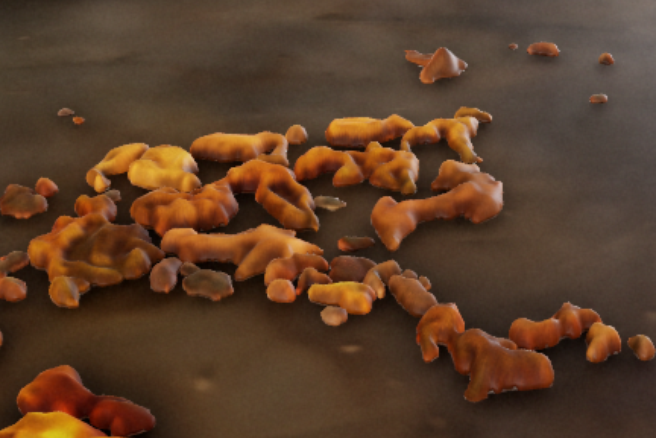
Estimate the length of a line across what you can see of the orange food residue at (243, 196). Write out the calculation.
Real size ≈ 4.9 cm
Edges: (133, 200), (311, 195)
Size in pixels = sqrt((311 - 133)^2 + (200 - 195)^2) = 178 px
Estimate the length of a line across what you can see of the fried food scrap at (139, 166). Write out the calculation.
Real size ≈ 3.0 cm
Edges: (94, 166), (197, 168)
Size in pixels = sqrt((197 - 94)^2 + (168 - 166)^2) = 103 px
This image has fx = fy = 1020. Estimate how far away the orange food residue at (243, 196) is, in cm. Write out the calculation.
Distance from the camera = focal length * real size / size in pixels = 1020 * 4.9 / 178 = 28.1 cm
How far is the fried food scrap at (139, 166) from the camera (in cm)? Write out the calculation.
Distance from the camera = focal length * real size / size in pixels = 1020 * 3.0 / 103 = 29.7 cm
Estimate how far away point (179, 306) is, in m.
0.250
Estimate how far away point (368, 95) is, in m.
0.361
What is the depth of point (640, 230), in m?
0.283
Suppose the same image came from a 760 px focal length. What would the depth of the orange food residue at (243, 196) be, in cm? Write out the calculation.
Distance from the camera = focal length * real size / size in pixels = 760 * 4.9 / 178 = 20.9 cm
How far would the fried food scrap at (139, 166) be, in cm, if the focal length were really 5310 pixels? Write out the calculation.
Distance from the camera = focal length * real size / size in pixels = 5310 * 3.0 / 103 = 154.7 cm
